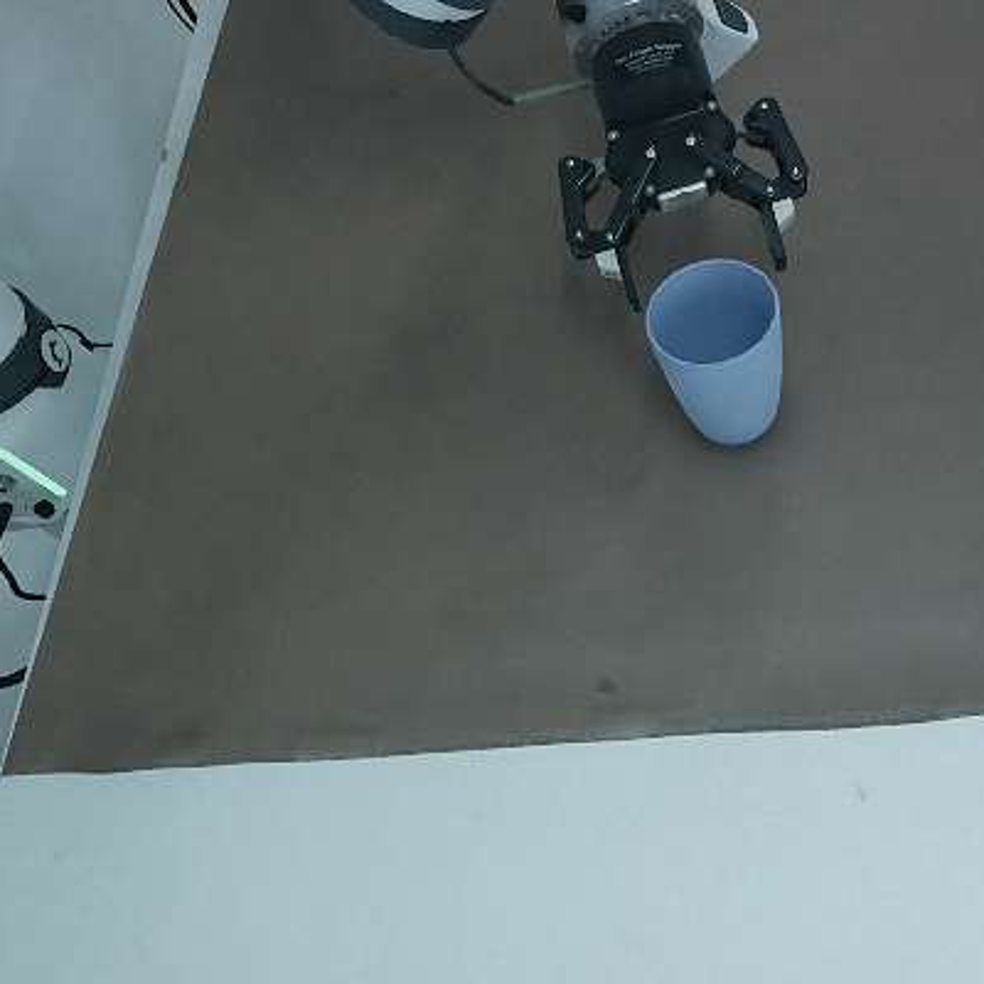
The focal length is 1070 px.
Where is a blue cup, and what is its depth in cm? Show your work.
Location: (709, 330)
Edges: (687, 265), (767, 426)
Size in pixels = sqrt((767 - 687)^2 + (426 - 265)^2) = 180 px
Real size ≈ 11.4 cm
Depth = focal length * real size / size in pixels = 1070 * 11.4 / 180 = 67.8 cm
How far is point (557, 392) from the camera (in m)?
0.75
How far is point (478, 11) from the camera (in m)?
0.70
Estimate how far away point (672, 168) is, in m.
0.66
